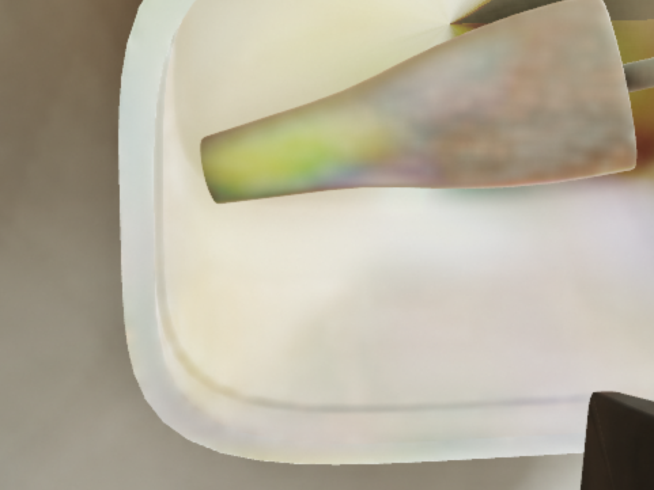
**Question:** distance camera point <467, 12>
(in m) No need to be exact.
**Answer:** 0.23 m

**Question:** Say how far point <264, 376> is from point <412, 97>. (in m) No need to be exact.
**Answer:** 0.05 m

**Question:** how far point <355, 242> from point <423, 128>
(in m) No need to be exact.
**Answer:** 0.03 m

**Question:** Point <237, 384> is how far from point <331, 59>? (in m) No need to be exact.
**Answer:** 0.06 m

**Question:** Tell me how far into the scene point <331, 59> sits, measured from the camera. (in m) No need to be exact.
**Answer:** 0.23 m

